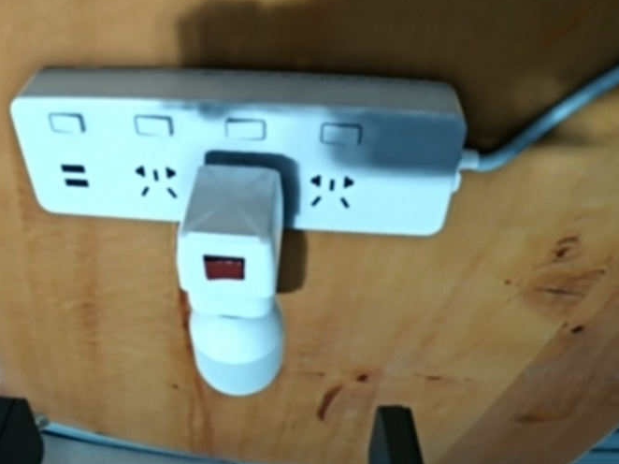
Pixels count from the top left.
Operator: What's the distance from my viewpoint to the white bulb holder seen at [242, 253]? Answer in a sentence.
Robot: Seen from the camera, the white bulb holder seen at [242, 253] lies at a depth of 226mm.
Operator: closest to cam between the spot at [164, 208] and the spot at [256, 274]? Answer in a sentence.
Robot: Depth-wise, of the spot at [164, 208] and the spot at [256, 274], the nearer is the spot at [256, 274].
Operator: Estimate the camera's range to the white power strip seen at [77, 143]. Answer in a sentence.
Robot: From the viewpoint of this photo, the white power strip seen at [77, 143] is 260mm away.
